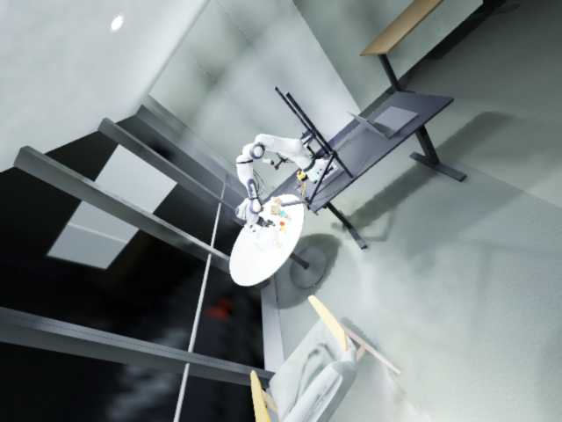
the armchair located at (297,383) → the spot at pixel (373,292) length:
0.89 m
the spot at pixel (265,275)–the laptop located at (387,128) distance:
1.47 m
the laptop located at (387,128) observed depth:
1.56 m
